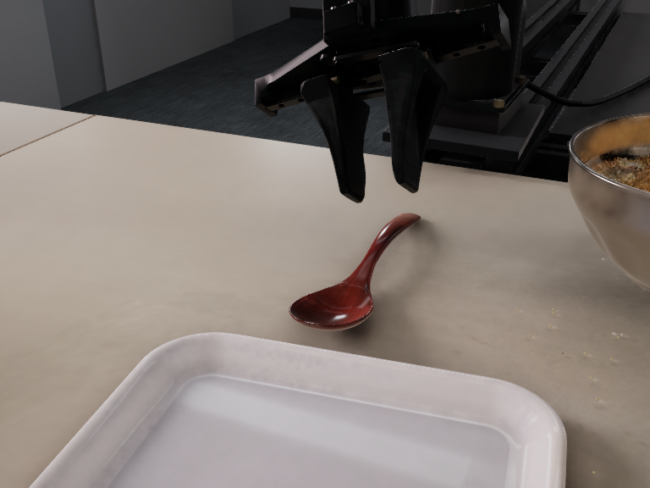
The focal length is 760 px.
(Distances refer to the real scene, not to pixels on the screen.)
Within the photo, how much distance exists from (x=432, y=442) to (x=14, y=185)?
414 millimetres

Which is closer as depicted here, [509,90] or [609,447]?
[609,447]

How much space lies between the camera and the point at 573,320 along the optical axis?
1.350 ft

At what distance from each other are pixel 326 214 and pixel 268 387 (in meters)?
0.202

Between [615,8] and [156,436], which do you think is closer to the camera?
[156,436]

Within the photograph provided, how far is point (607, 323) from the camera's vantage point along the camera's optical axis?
409 mm

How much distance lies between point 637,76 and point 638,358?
0.597 metres

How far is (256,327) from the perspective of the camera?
0.409m

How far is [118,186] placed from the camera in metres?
0.587

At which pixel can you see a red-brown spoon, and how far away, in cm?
[336,312], 41.1 cm

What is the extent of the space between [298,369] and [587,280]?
0.640 ft

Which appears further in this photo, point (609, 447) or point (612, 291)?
point (612, 291)

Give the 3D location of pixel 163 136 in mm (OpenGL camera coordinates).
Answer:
(-147, 98, -691)

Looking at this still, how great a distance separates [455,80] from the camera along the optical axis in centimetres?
60.2

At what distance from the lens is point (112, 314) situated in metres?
0.422

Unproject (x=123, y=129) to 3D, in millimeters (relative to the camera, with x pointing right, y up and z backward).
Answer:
(-189, 108, -712)

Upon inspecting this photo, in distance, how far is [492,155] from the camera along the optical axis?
23.03 inches

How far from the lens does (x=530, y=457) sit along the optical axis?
0.310 metres
